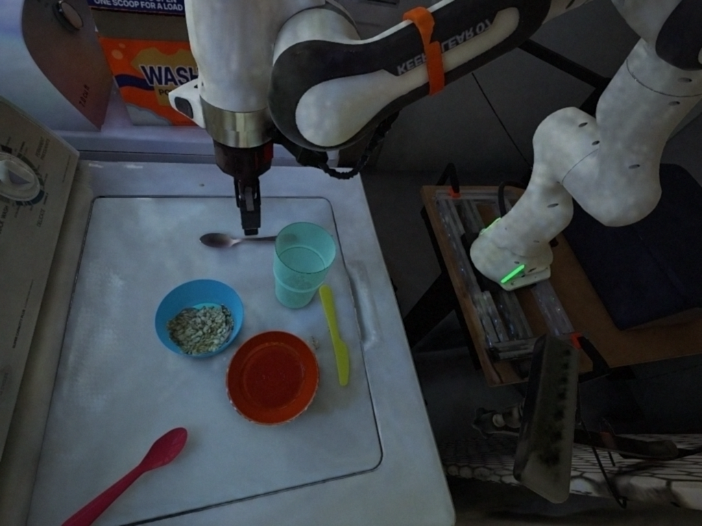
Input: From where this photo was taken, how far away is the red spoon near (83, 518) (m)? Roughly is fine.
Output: Roughly 0.40 meters from the viewpoint.
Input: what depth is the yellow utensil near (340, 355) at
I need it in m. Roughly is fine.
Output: Around 0.57 meters.
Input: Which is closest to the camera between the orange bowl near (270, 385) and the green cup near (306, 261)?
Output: The orange bowl, by the look of it.
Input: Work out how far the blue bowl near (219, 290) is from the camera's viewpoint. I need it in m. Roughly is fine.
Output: Maybe 0.55 meters.
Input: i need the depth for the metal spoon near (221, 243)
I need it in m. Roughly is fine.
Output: Around 0.63 meters.
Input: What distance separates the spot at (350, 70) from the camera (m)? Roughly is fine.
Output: The depth is 0.29 meters.
